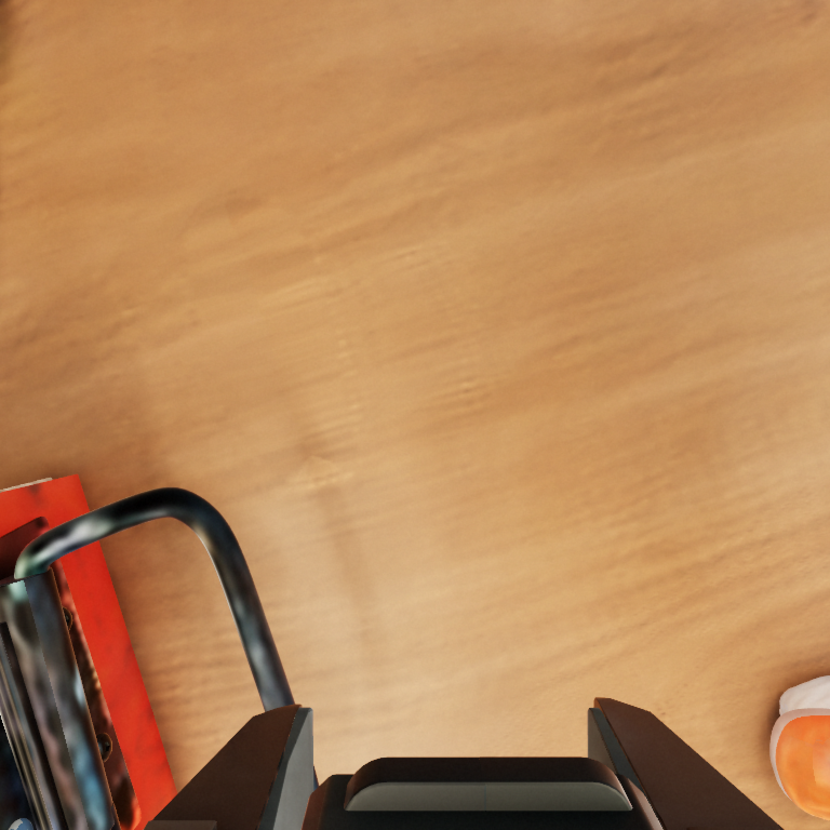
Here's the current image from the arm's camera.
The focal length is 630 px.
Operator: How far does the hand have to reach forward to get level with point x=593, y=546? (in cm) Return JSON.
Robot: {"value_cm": 6.6}
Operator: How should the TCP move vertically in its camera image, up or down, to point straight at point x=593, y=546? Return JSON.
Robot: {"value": "up"}
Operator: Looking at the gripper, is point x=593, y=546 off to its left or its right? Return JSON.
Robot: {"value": "right"}
